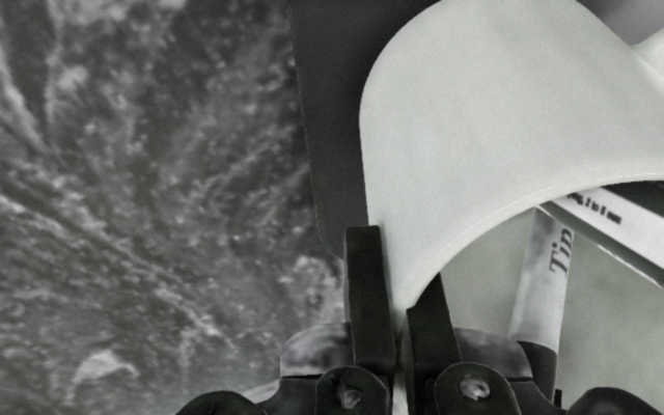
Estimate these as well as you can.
distance camera to point (646, 103)	4.5 inches.
distance from camera to the marker at (549, 289)	5.7 inches.
sensor-to-point (455, 83) distance	5.4 inches.
point (563, 190) z-depth	3.9 inches.
depth at point (518, 122)	4.6 inches.
estimated depth of point (335, 1)	7.6 inches.
depth of point (653, 340)	6.1 inches.
d(point (356, 73), point (335, 1))	0.9 inches.
